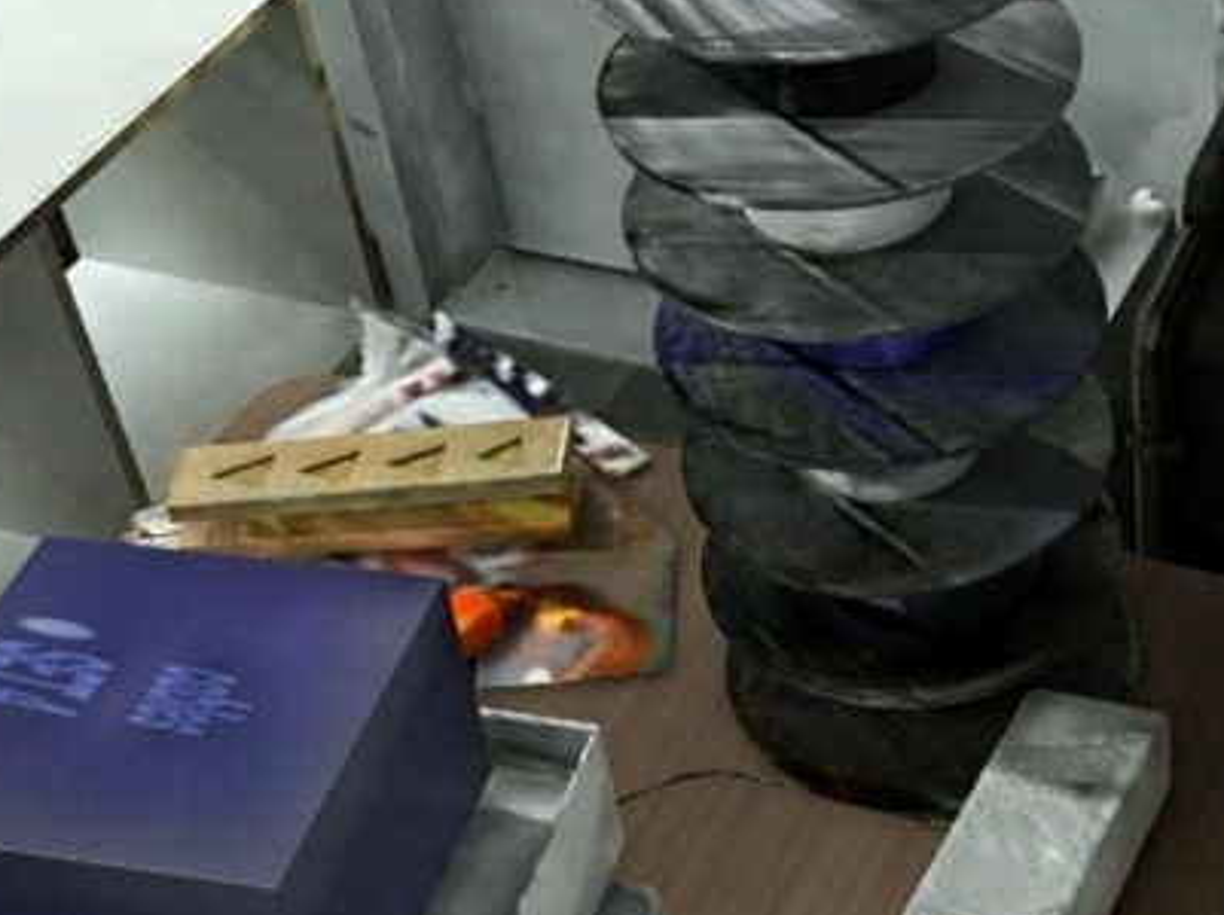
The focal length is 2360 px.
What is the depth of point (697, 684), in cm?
118.2
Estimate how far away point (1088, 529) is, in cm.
113.4
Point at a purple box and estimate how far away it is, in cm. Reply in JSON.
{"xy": [148, 730], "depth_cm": 84.8}
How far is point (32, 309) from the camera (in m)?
1.517
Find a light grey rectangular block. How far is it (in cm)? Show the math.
Location: (1057, 858)
Edge pixels: (958, 816), (1119, 892)
Span in pixels = √((1119 − 958)² + (892 − 816)²) = 178 px
True span ≈ 8.1 cm
Distance = focal length × true span / span in pixels = 2360 × 8.1 / 178 = 107.4 cm
